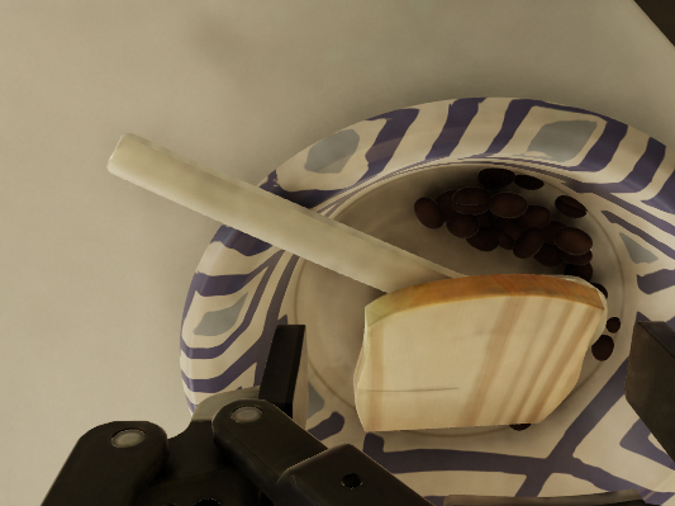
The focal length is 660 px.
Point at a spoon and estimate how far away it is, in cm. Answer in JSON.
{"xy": [395, 274], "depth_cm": 15.8}
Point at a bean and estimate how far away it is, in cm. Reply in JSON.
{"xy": [533, 241], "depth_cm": 18.3}
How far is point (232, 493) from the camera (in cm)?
11.0
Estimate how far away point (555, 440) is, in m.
0.215
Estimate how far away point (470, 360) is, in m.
0.179
